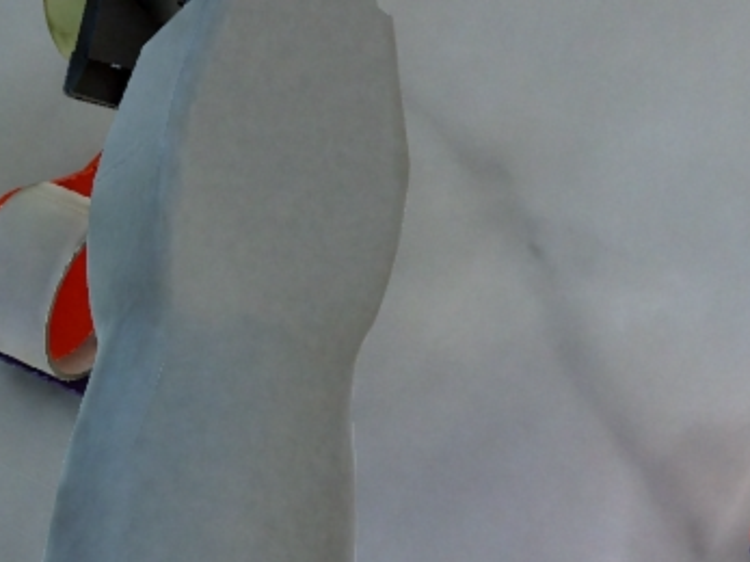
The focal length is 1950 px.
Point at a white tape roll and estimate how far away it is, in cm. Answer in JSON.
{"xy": [9, 301], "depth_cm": 91.7}
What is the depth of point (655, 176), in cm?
100.0
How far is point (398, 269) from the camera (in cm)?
98.9
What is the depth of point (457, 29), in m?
1.08
